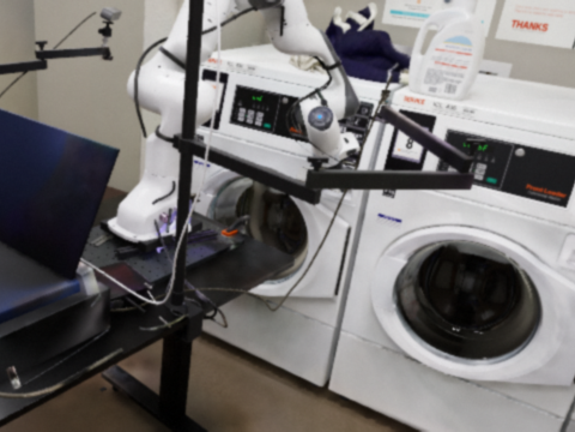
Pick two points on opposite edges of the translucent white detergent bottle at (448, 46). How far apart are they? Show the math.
Actual span ≈ 18.5 cm
Edge pixels: (415, 40), (482, 54)
Span in the image = √((482 − 415)² + (54 − 40)²) = 68 px
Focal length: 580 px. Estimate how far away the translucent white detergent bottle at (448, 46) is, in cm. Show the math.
Depth = focal length × actual span / span in the image = 580 × 18.5 / 68 = 157.8 cm
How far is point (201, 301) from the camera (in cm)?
128.8
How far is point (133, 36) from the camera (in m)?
3.047
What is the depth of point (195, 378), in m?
2.173
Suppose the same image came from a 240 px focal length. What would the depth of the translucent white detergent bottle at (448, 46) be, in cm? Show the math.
Depth = focal length × actual span / span in the image = 240 × 18.5 / 68 = 65.3 cm
